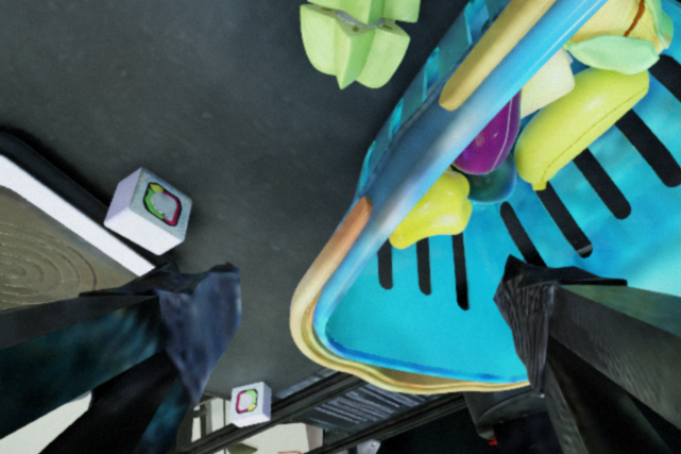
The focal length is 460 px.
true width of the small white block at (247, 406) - 0.043 metres
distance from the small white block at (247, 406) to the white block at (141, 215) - 0.308 metres
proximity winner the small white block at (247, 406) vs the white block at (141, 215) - the white block
